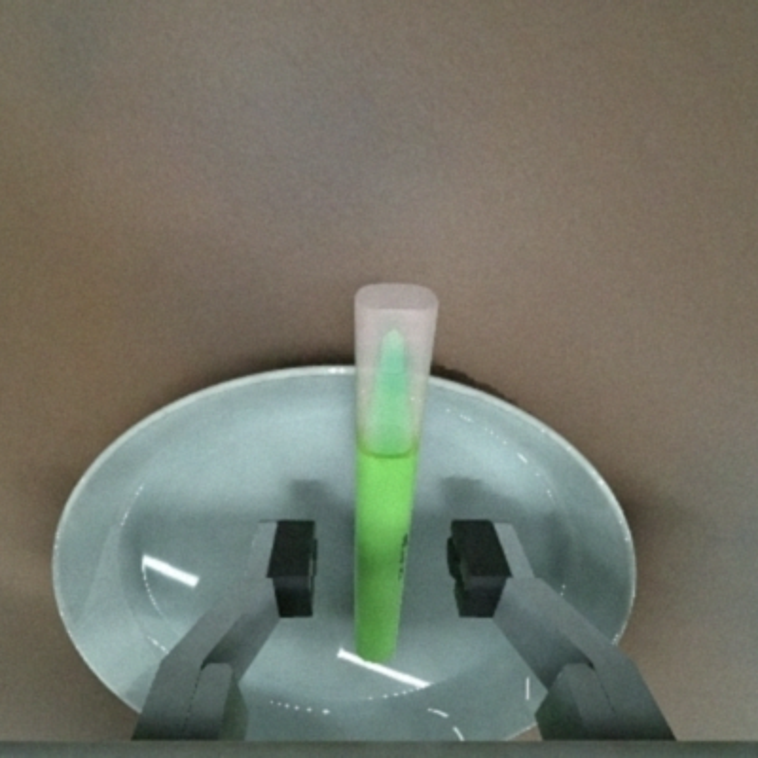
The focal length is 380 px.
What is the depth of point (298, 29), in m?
0.08
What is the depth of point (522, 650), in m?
0.09
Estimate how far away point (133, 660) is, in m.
0.14
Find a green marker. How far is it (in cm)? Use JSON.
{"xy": [379, 597], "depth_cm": 11.3}
